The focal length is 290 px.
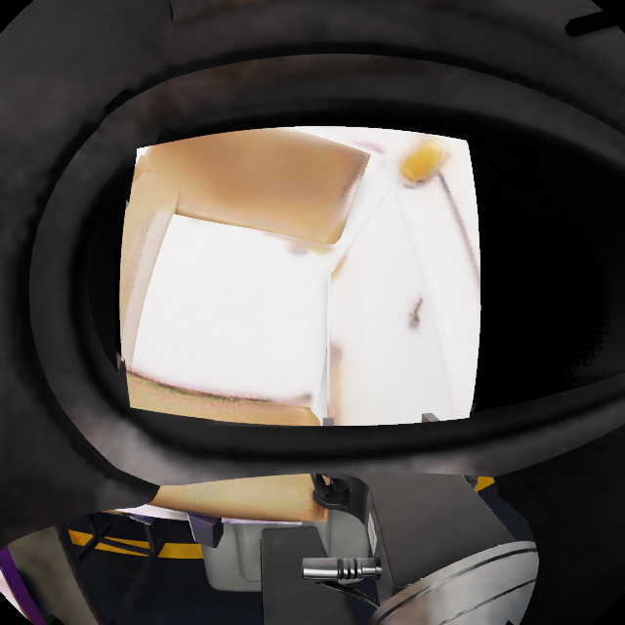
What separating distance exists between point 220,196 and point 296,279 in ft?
0.497

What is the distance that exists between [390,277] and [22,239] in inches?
14.65

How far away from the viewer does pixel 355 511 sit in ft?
0.359

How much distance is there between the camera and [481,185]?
1.4cm

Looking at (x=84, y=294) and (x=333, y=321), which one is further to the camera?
(x=333, y=321)

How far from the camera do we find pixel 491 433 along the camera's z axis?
1.6 cm

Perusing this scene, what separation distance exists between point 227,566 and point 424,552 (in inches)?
37.67

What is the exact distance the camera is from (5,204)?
0.010 metres

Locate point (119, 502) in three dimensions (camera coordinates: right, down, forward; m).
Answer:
(-0.011, 0.010, 0.011)

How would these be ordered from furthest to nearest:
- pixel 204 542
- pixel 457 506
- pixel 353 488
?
pixel 204 542, pixel 353 488, pixel 457 506

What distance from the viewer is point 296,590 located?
38.2 centimetres

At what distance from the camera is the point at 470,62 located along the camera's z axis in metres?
0.012

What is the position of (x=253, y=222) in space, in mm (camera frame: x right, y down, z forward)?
(-76, -116, 352)

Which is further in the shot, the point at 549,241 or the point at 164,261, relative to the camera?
the point at 164,261

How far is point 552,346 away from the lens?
0.046ft

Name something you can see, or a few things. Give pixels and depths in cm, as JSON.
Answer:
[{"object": "white flat panel", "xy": [383, 327], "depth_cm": 34.8}]

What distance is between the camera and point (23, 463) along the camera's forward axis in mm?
9
